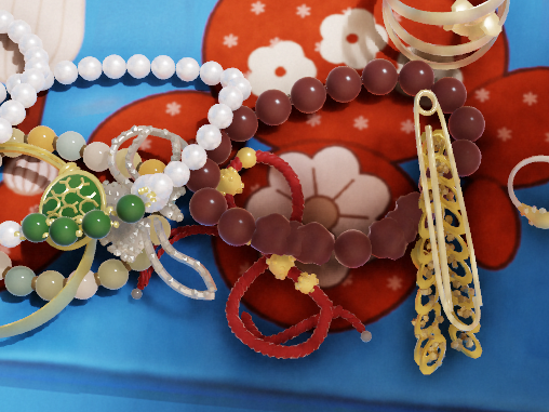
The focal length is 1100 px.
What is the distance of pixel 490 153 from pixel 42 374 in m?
0.15

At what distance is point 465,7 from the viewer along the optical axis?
0.34m

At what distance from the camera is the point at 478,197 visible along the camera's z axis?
33.5 cm

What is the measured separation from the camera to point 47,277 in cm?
32.6

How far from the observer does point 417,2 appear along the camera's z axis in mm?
363

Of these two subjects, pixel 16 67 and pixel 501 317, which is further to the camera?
pixel 16 67

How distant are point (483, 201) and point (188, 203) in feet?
0.30

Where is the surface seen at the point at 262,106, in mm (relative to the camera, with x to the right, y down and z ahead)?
(-4, -30, 341)

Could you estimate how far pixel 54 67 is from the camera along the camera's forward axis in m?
0.36

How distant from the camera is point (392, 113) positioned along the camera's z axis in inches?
13.71

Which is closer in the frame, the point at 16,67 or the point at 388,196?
the point at 388,196

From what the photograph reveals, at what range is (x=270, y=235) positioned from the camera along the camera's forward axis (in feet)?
1.04

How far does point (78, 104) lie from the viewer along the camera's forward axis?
14.10 inches

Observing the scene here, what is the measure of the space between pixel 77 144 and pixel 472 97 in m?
0.12

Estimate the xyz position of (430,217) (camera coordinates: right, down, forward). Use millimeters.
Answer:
(45, 3, 315)

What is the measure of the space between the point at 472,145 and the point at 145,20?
0.383 ft
